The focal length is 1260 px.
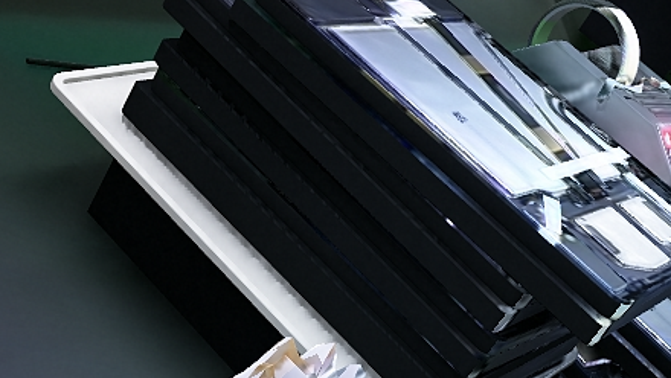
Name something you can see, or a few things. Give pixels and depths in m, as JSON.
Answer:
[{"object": "opened tablet", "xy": [568, 191], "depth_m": 0.605}, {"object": "white tape roll", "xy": [627, 66], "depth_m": 0.993}]

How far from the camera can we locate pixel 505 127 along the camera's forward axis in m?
0.62

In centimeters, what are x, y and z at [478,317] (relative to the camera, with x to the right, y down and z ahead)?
(6.5, 5.9, 57.2)

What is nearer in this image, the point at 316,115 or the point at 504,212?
the point at 504,212

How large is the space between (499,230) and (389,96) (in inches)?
3.27

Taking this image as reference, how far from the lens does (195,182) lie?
0.67m

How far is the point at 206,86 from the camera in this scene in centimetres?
65.7

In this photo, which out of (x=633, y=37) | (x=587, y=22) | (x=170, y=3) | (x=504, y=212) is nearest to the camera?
(x=504, y=212)

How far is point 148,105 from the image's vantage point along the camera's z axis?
67.7 cm

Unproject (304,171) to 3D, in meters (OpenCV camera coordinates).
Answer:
(-0.015, -0.009, 0.628)

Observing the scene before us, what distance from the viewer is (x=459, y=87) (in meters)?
0.64

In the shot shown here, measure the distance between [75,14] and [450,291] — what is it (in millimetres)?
449

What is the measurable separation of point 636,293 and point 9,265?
32.5 centimetres

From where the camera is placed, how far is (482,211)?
0.57 m

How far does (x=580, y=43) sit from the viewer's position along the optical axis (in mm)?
1450

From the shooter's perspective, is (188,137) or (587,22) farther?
(587,22)

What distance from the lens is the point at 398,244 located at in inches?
23.55

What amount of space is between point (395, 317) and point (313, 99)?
113 mm
